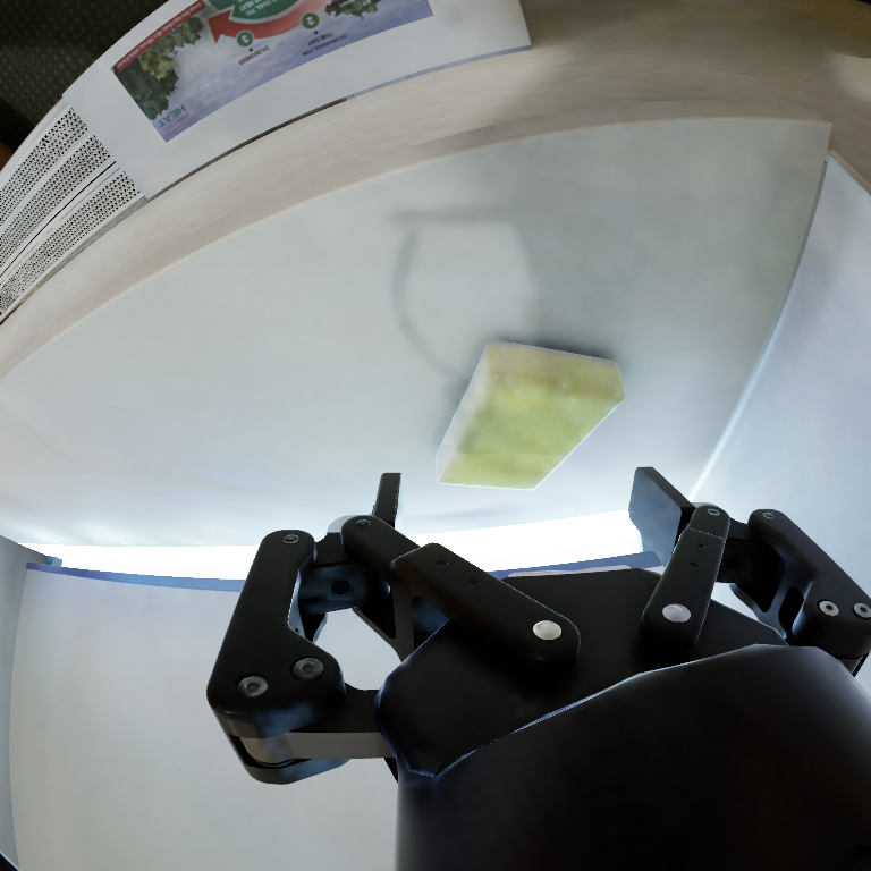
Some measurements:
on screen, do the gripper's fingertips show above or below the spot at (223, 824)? above
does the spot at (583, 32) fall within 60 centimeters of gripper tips yep
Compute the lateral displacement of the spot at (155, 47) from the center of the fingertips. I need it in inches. left: 8.2 inches
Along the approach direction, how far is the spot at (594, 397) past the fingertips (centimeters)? ~3.0 centimeters
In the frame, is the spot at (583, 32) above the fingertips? yep
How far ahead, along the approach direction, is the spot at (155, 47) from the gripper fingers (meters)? ~0.081 meters
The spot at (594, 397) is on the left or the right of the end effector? right
